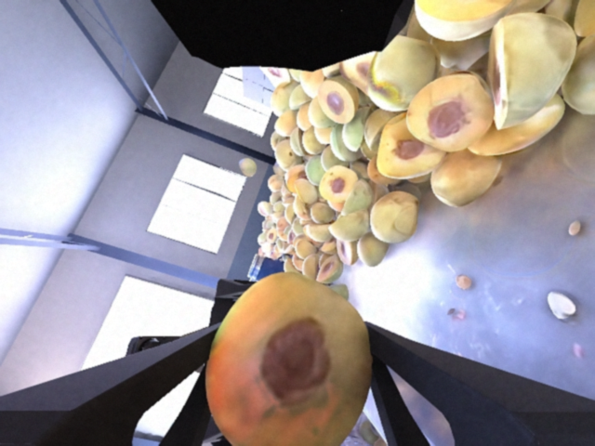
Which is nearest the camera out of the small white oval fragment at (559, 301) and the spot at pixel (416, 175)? the small white oval fragment at (559, 301)
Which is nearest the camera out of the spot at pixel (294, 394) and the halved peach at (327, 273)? the spot at pixel (294, 394)
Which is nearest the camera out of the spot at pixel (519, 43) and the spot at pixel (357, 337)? the spot at pixel (357, 337)
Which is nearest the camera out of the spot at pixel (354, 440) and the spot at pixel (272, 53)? the spot at pixel (272, 53)
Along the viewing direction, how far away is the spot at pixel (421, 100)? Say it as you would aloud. one hundred ninety-six millimetres
